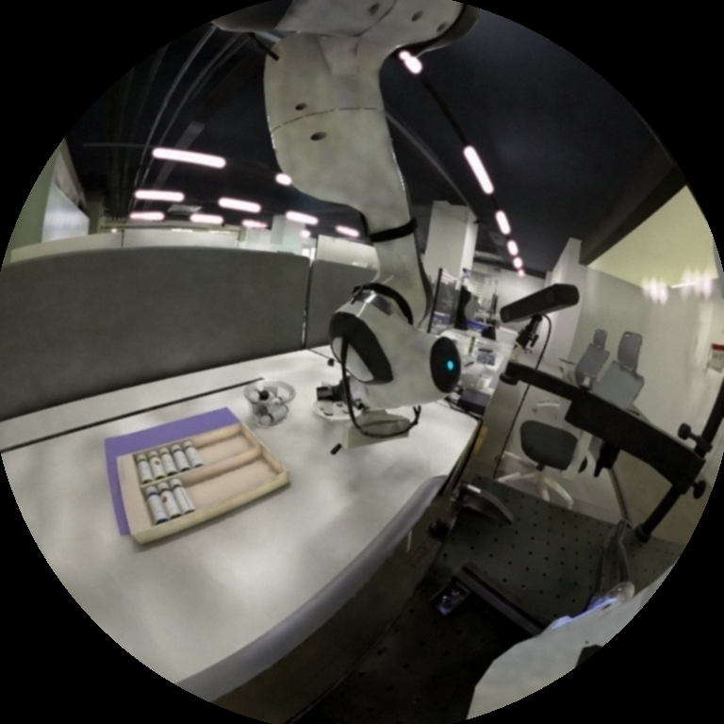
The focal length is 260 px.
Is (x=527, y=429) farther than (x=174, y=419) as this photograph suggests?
Yes

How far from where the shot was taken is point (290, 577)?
9.34 inches

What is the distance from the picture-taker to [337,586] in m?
0.24

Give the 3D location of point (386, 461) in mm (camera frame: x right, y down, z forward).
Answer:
(52, 205, 502)

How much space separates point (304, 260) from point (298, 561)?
1.00 m

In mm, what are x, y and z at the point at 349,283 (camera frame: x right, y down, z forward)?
(-64, -398, 1257)

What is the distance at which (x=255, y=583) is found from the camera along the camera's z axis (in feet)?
0.71

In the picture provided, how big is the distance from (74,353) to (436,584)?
935mm

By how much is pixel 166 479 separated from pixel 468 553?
458 mm

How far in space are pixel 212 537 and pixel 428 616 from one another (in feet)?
0.97

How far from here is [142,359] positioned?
0.58 m

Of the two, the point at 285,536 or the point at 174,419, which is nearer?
the point at 285,536

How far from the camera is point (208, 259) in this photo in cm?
66.9

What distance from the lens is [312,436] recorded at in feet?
1.80

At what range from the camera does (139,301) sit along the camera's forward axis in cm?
52.6

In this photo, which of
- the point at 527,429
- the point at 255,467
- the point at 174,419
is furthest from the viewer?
the point at 527,429

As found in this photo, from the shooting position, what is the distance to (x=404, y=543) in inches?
35.87
